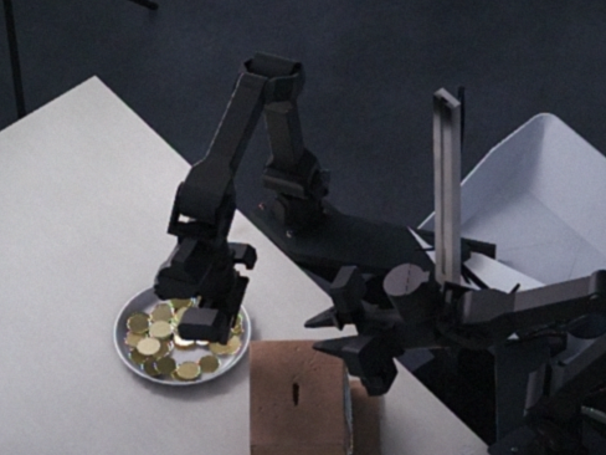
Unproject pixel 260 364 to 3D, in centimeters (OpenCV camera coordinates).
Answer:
(-6.1, 19.5, 449.5)

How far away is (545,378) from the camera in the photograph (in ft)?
14.269

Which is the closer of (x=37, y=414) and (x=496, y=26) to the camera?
(x=37, y=414)

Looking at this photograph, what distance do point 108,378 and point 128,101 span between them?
149.8 cm

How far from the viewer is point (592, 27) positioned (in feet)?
20.173

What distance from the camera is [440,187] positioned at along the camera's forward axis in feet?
14.593

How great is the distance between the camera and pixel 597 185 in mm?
4824

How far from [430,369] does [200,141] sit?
116.1 centimetres

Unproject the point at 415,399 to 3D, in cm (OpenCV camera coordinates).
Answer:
(16.3, 24.9, 458.0)

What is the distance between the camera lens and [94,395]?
459.8 cm

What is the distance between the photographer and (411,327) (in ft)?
14.053

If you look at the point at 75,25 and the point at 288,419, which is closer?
the point at 288,419

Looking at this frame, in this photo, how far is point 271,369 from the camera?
14.725 feet

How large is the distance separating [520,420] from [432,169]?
1.439m

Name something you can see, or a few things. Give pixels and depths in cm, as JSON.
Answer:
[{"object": "light grey plate", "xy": [122, 328], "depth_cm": 467.0}, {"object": "brown cardboard box", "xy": [291, 427], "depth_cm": 441.7}]

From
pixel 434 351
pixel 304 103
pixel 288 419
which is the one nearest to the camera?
pixel 288 419

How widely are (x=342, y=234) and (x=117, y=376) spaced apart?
16.39 inches

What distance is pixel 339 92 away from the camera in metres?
6.047
